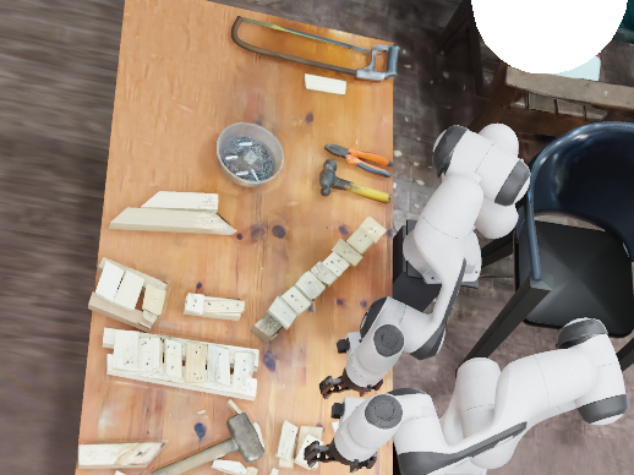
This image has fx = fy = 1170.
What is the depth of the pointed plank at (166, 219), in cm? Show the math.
Real span ≈ 28.4 cm
Edge pixels: (115, 217), (228, 223)
Span in pixels = √((228 − 115)² + (223 − 217)²) = 113 px
Depth = focal length × real span ÷ span in pixels = 1170 × 28.4 ÷ 113 = 294.1 cm
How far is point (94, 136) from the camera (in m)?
3.814
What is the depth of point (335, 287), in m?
3.005
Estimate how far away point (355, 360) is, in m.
2.602
